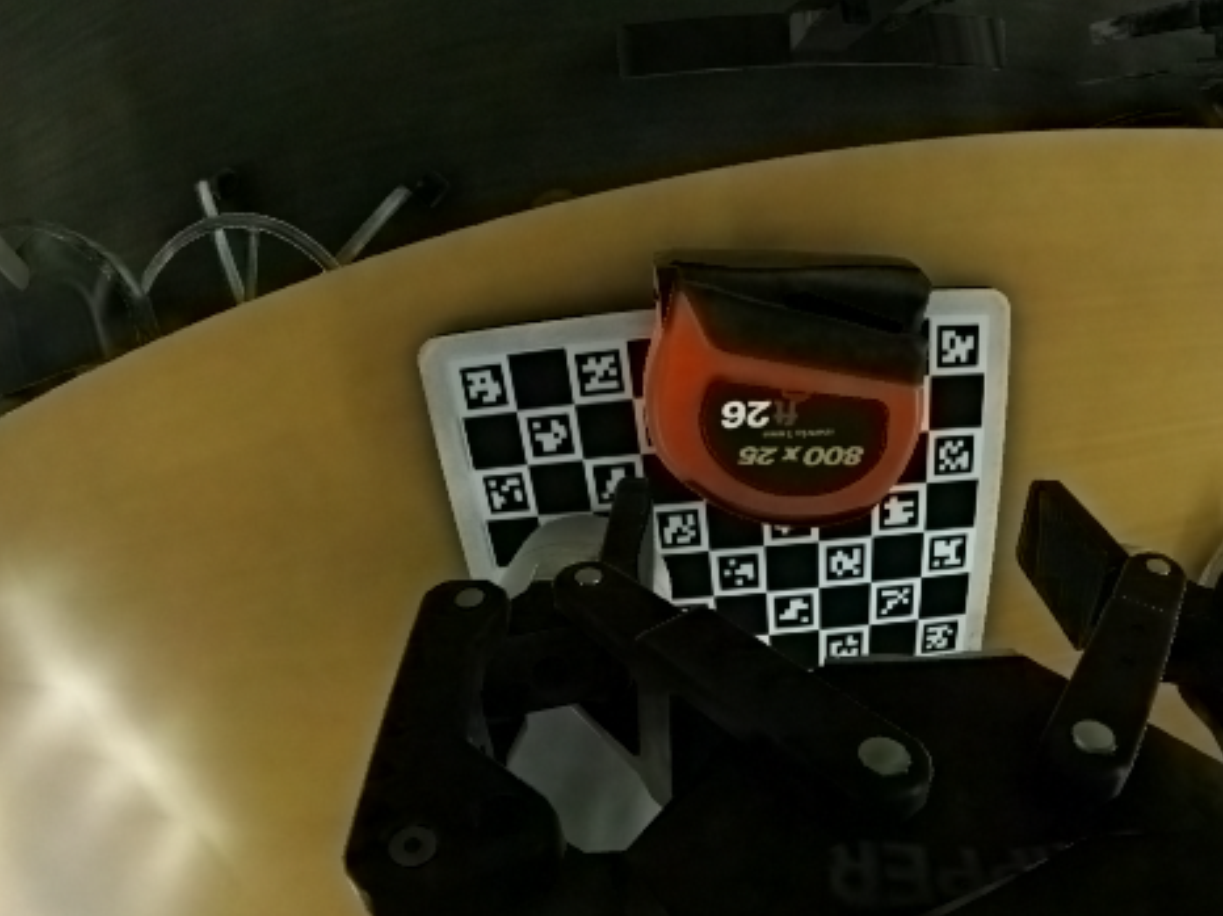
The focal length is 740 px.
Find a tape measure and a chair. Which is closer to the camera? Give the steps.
Tape measure: pixel (804, 426), depth ~ 19.8 cm
Chair: pixel (24, 311), depth ~ 47.2 cm
Comparison: 19.8 < 47.2
Closer: tape measure
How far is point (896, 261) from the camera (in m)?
0.192
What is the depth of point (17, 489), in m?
0.260
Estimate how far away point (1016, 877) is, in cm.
4.2
